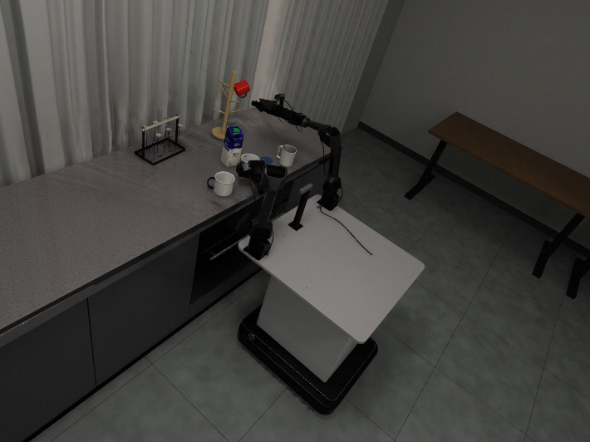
Looking at this photo, what's the depth of the black wire rack at [158, 124]? Tell me briefly. 2.04 m or so.
What depth does the camera see the spot at pixel [141, 189] at? Tell me briefly. 1.93 m, roughly.
Between the white cup at [226, 187] and the spot at pixel [395, 238], what's closest to the camera? Tell me briefly. The white cup at [226, 187] is nearer the lens.
how far behind the spot at pixel [125, 316], depth-wise, is the spot at pixel [200, 295]? Tell me briefly. Close to 0.48 m.
Give the depth of the wooden mug tree at [220, 134] relative to the camera. Tell me briefly. About 2.43 m from the camera.
how far is it the black wire rack at [158, 124] to the spot at pixel [141, 189]
Tell me briefly. The distance is about 0.35 m.
